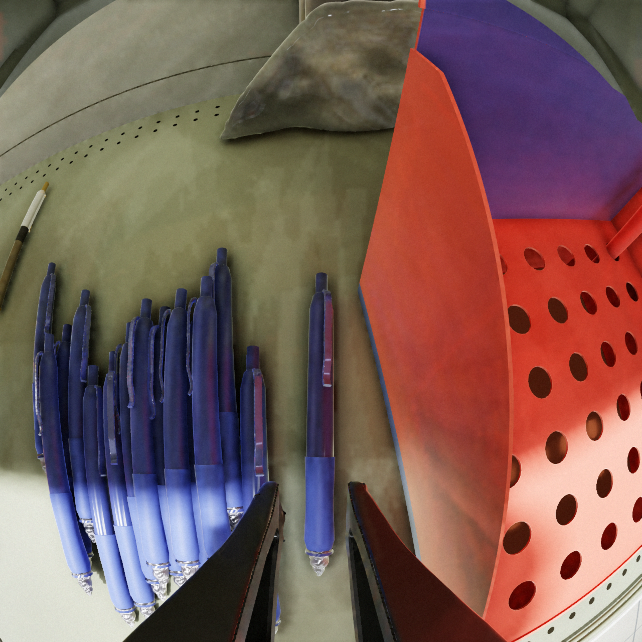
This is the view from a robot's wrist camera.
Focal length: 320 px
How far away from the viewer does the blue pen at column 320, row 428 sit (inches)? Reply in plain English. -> About 4.9 inches.
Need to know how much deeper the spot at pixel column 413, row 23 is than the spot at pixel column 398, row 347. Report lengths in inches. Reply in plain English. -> Close to 1.0 inches.
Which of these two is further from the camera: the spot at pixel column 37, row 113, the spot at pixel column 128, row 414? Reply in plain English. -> The spot at pixel column 37, row 113 is deeper.
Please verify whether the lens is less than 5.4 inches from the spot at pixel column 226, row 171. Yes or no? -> no
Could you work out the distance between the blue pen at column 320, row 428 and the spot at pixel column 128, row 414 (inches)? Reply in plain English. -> Just about 3.5 inches.
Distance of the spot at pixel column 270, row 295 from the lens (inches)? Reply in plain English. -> Looks like 6.3 inches.
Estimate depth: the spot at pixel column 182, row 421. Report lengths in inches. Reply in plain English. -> Close to 4.8 inches.
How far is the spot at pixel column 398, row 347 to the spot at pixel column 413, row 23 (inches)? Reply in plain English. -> It's about 8.0 inches.
